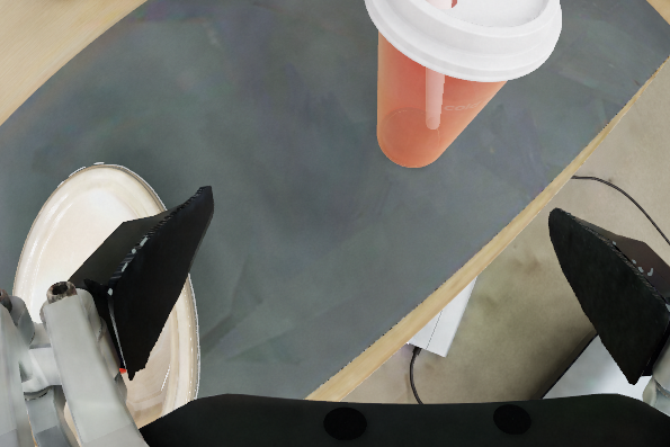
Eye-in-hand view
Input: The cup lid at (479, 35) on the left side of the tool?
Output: no
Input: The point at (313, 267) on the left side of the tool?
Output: yes
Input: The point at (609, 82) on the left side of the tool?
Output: no
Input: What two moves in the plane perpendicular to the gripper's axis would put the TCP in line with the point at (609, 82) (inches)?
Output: 9.7 to the right, 0.7 up
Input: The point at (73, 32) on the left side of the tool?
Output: yes
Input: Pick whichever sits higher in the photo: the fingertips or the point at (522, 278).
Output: the fingertips
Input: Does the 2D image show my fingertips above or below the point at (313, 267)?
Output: above
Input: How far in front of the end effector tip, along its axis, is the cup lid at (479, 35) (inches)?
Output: 1.5
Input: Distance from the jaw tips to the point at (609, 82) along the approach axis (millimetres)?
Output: 264
